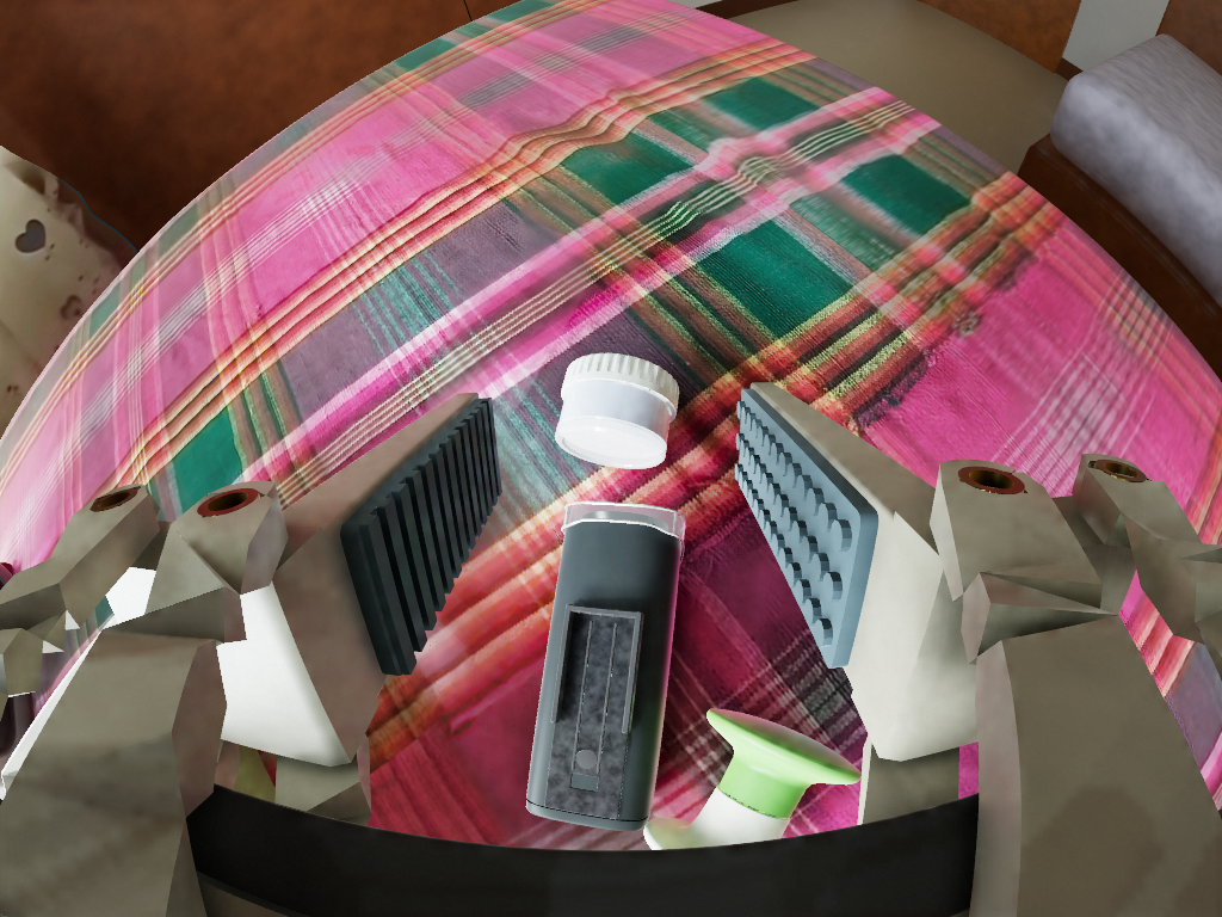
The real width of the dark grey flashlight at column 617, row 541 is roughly 1.0 inches.
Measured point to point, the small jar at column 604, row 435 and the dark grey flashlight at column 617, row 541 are 1.0 inches apart.
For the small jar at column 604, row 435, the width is 1.0 inches.
